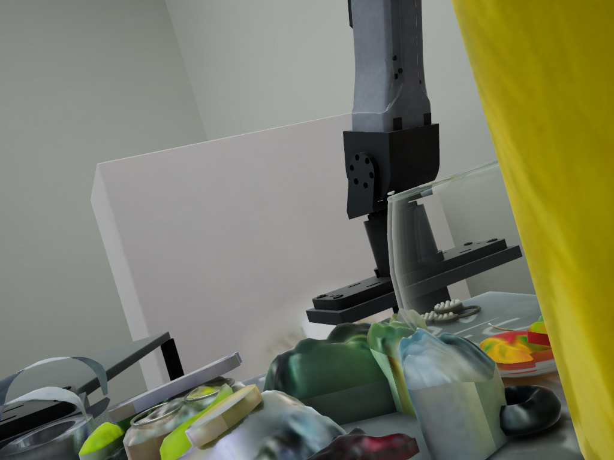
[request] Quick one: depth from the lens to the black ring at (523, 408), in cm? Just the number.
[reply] 14.5
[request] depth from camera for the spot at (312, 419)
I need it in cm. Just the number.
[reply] 16.4
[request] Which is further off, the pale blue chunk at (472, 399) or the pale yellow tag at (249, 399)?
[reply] pale yellow tag
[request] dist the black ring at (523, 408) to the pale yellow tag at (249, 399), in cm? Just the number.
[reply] 8.3
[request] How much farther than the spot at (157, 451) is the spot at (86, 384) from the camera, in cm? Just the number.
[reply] 35.3
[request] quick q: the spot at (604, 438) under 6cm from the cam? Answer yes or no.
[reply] no
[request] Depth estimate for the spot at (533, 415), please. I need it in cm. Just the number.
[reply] 14.3
